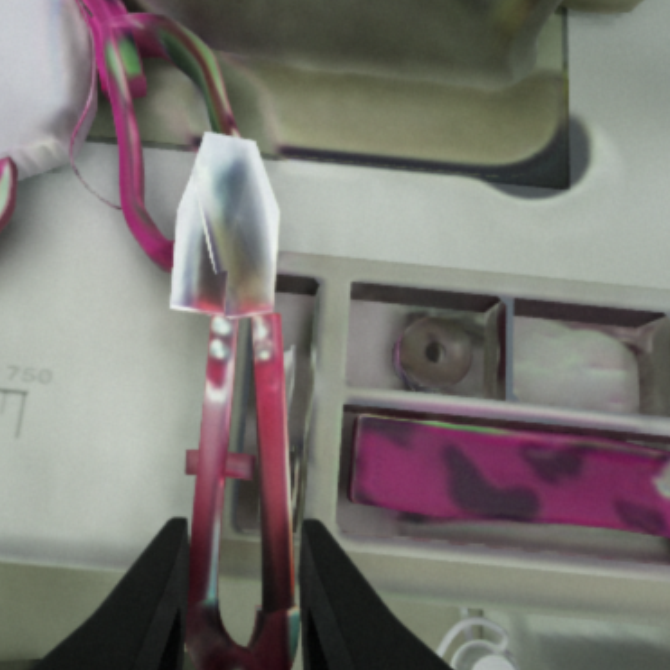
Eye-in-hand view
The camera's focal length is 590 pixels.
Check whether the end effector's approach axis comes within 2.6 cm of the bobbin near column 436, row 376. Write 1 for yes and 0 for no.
0
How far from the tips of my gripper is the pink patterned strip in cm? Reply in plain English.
Distance from the claw tips to the pink patterned strip is estimated at 10.2 cm.
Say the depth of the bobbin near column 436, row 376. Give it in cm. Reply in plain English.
The camera depth at the bobbin near column 436, row 376 is 16.4 cm.
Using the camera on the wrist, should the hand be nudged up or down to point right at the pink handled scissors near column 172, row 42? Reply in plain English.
From the wrist cam's viewpoint, getting the tool on the pink handled scissors near column 172, row 42 means going up.
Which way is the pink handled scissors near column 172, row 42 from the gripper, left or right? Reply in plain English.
To reach the pink handled scissors near column 172, row 42, the hand has to go left.
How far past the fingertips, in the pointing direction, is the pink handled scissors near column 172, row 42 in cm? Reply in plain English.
The fingertips would come level with the pink handled scissors near column 172, row 42 after a forward move of 10.6 cm.
